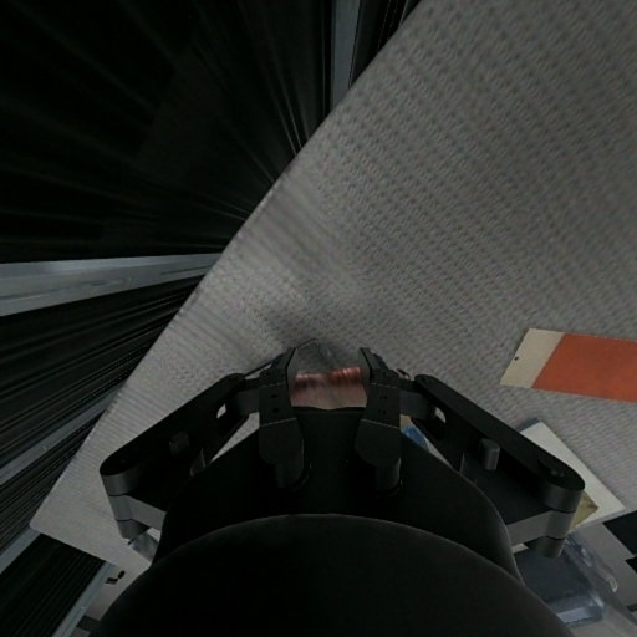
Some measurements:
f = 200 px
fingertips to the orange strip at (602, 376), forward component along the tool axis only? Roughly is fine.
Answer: Roughly 6 cm.
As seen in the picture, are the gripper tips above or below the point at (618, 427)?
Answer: Above.
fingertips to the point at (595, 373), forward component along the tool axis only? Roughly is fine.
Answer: Roughly 6 cm.
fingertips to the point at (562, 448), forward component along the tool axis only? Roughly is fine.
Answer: Roughly 7 cm.
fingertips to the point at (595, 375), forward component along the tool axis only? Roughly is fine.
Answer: Roughly 6 cm.
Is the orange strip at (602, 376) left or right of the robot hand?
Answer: Right.
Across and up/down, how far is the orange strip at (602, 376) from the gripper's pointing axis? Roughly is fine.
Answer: 29 cm right / 4 cm down.
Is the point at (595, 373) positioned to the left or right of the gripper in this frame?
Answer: Right.
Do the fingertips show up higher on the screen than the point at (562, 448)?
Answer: Yes.
